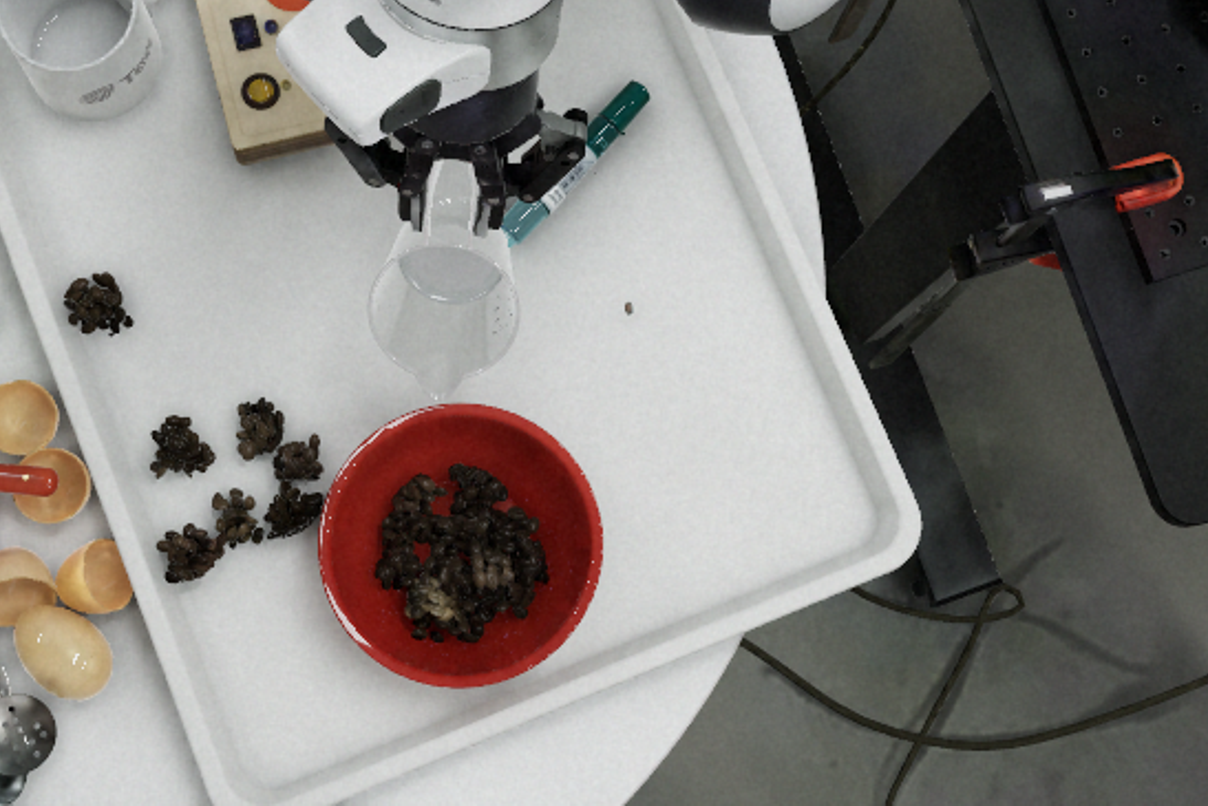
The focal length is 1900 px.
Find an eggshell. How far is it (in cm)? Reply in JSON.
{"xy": [27, 416], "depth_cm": 114.0}
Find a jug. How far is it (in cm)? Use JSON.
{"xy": [442, 279], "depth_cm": 112.2}
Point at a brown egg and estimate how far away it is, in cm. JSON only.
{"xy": [56, 654], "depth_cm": 107.4}
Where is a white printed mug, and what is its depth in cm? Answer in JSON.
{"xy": [100, 73], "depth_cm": 109.6}
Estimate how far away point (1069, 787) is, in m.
1.882
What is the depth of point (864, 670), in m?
1.887
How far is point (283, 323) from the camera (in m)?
1.159
